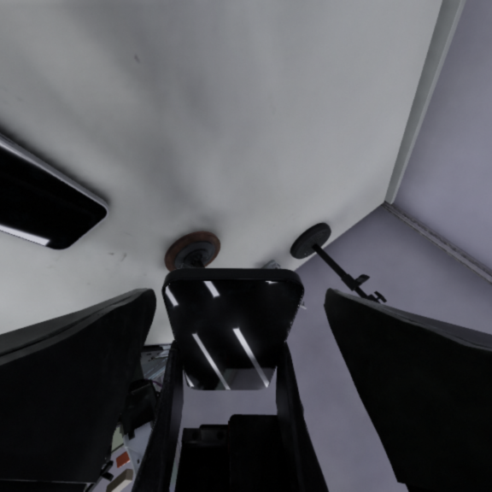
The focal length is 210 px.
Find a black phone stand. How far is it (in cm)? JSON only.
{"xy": [319, 231], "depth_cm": 49.0}
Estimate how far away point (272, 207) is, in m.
0.37
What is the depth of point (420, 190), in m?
0.49
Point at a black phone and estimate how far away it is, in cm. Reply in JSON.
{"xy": [218, 319], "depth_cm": 12.0}
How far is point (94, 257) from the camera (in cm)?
26.3
